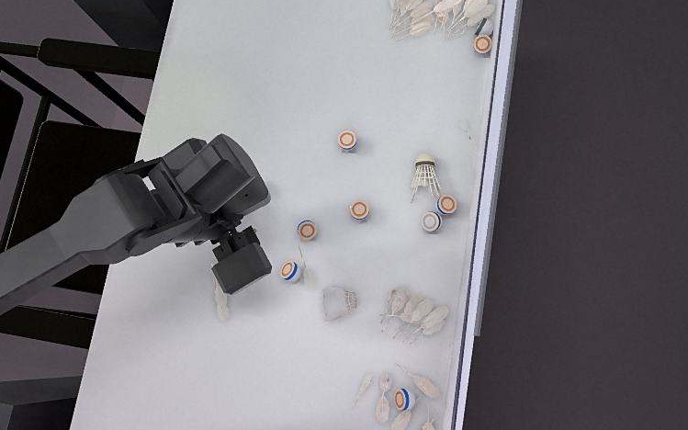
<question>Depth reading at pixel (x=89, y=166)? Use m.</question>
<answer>Roughly 1.309 meters.</answer>
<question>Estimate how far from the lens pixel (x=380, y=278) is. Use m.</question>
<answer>Roughly 0.917 meters.</answer>
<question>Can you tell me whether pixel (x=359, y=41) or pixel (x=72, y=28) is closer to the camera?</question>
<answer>Pixel (x=359, y=41).</answer>
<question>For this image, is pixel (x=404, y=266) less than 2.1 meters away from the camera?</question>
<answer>Yes.</answer>
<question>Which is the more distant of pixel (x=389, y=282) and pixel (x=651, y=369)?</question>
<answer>Pixel (x=651, y=369).</answer>
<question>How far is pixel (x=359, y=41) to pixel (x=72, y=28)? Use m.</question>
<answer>Roughly 1.244 meters.</answer>
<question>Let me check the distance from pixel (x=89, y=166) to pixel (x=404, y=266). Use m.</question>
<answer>Roughly 0.722 meters.</answer>
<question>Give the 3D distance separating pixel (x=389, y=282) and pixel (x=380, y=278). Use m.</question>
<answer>Roughly 0.014 meters.</answer>
